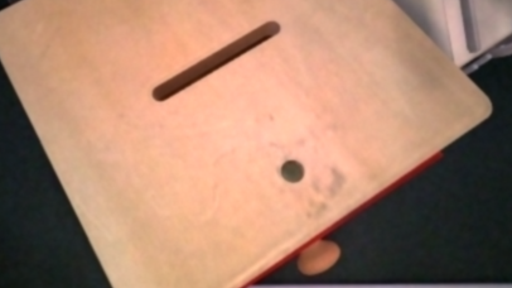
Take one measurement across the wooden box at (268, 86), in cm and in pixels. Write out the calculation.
True size ≈ 15.0 cm
Edge pixels: (64, 188), (408, 17)
Size in pixels = √((408 − 64)² + (188 − 17)²) = 384 px
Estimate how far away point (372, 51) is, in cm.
9.8
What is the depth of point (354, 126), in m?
0.091
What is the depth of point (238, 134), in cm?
9.2
